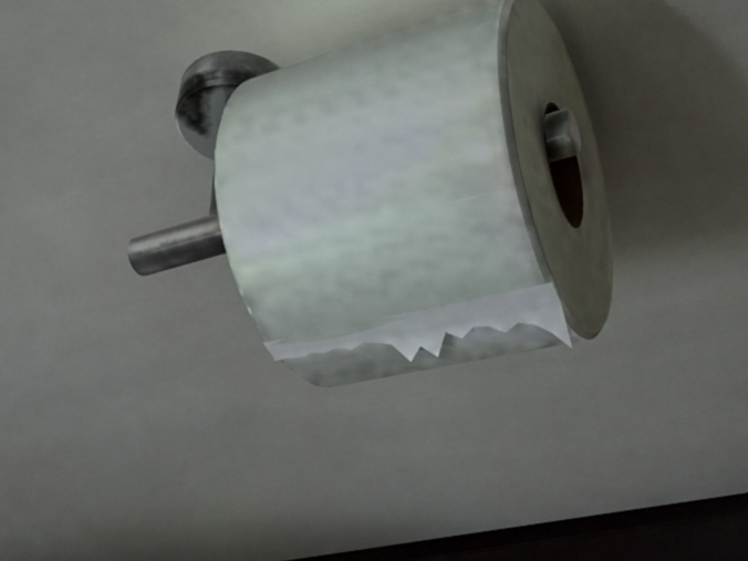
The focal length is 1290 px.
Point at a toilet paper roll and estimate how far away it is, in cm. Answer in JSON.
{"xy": [387, 227], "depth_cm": 41.5}
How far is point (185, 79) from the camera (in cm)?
50.8
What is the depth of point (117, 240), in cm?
61.1
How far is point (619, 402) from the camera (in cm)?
69.3
